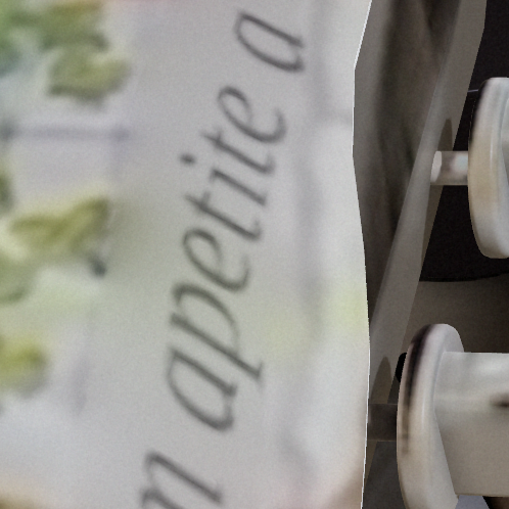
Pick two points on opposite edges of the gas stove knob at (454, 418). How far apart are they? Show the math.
True size ≈ 3.4 cm
Edges: (437, 324), (468, 495)
Apparent size = √((468 - 437)² + (495 - 324)²) = 174 px
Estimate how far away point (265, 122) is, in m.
0.289
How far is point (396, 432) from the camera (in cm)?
36.9
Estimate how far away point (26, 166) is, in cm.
27.6
